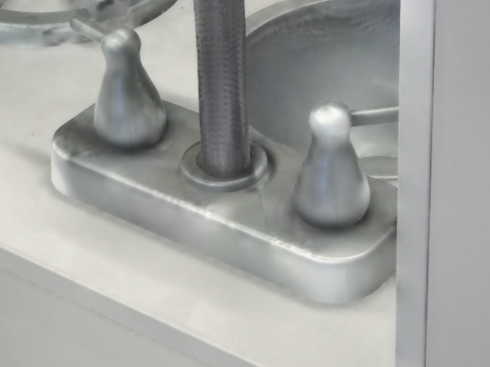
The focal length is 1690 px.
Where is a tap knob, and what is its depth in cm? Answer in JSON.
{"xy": [118, 112], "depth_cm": 67.9}
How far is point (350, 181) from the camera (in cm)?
63.4
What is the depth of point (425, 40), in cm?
49.0
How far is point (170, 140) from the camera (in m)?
0.695
